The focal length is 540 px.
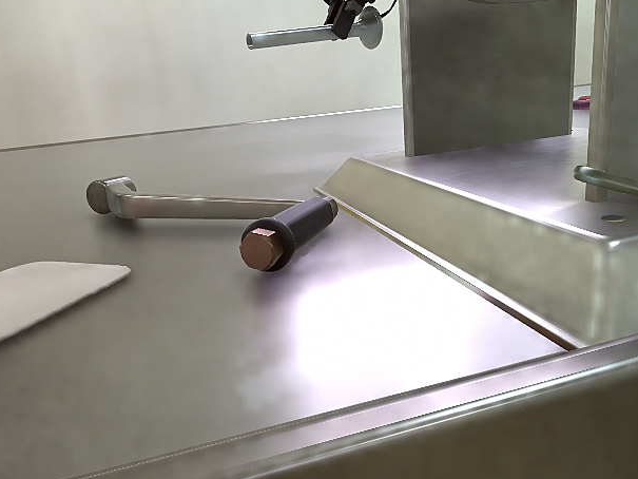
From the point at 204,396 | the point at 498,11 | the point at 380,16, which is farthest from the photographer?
the point at 380,16

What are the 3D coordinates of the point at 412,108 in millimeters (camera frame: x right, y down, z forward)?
(62, -87, 356)

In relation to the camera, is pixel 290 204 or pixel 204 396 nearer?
pixel 204 396

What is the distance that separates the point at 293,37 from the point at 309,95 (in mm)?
1399

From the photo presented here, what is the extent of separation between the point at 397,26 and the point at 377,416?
2.081m

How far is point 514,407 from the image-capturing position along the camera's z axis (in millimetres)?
126

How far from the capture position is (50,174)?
660 mm

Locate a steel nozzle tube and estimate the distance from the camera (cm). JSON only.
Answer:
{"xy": [309, 36], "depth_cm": 63.0}

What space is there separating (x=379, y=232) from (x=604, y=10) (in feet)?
0.475

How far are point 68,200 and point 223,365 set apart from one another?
14.45 inches

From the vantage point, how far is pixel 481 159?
32.9cm

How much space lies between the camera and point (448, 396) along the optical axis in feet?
0.422

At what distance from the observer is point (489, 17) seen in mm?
356

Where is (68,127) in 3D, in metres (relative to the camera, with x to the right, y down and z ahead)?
(-0.832, -0.372, 1.797)

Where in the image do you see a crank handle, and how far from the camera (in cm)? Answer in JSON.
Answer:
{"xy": [270, 229], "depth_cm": 23.8}

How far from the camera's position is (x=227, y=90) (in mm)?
1904

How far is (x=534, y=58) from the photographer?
0.373 m

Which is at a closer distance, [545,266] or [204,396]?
[204,396]

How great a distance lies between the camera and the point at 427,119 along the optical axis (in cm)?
36.2
